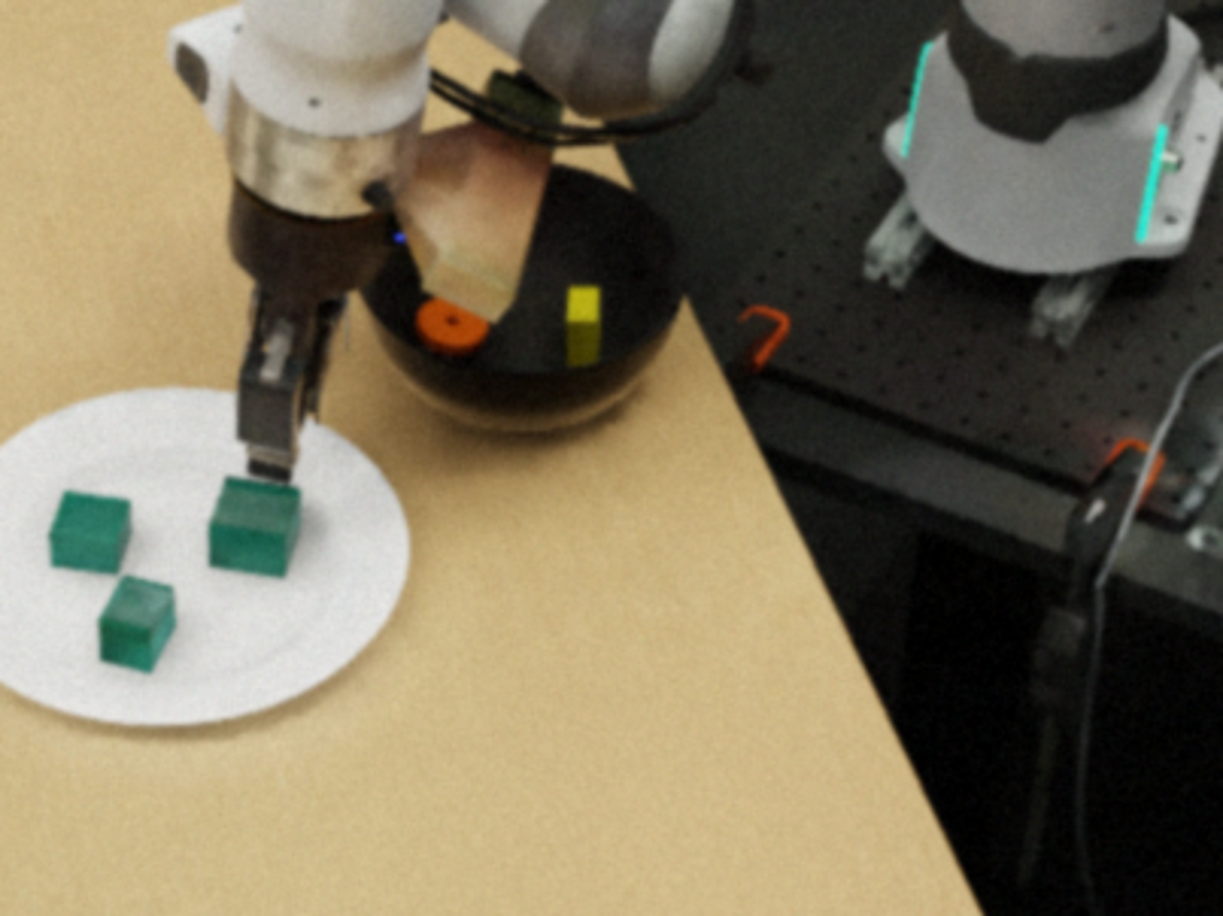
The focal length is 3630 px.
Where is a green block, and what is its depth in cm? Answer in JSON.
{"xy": [150, 623], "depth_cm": 172.1}
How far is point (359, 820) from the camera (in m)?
1.680
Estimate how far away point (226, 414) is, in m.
1.843
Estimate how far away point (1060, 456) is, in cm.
201.6
